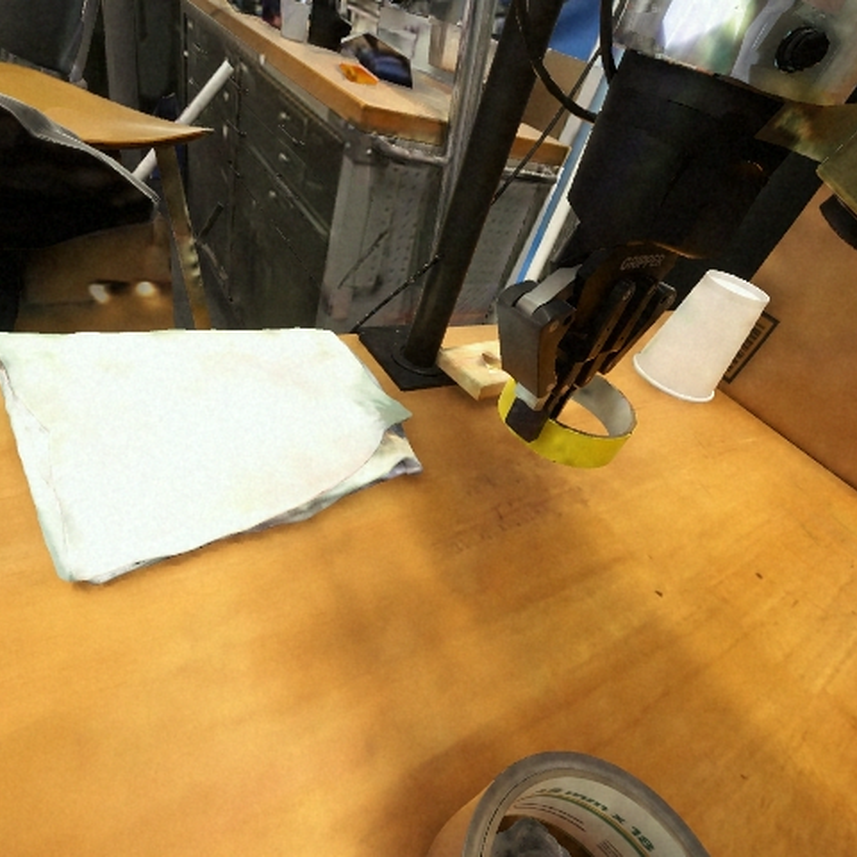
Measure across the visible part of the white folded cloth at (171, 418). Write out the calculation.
Physical size ~ 21.0 cm
Edge pixels: (23, 465), (361, 360)
Size in pixels = sqrt((361 - 23)**2 + (465 - 360)**2) = 354 px
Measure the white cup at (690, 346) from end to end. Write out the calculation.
Physical size ~ 13.1 cm
Edge pixels: (664, 392), (732, 275)
Size in pixels = sqrt((732 - 664)**2 + (392 - 275)**2) = 135 px
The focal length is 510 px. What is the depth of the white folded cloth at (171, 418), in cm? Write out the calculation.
Distance = focal length * physical size / size in pixels = 510 * 21.0 / 354 = 30.3 cm
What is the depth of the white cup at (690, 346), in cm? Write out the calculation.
Distance = focal length * physical size / size in pixels = 510 * 13.1 / 135 = 49.5 cm
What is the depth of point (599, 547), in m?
0.33
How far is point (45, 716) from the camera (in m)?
0.18
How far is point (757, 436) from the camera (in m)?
0.50
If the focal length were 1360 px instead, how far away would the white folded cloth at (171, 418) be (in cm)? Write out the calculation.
Distance = focal length * physical size / size in pixels = 1360 * 21.0 / 354 = 80.7 cm
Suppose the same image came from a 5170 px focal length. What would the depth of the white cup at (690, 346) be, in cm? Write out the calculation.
Distance = focal length * physical size / size in pixels = 5170 * 13.1 / 135 = 501.7 cm
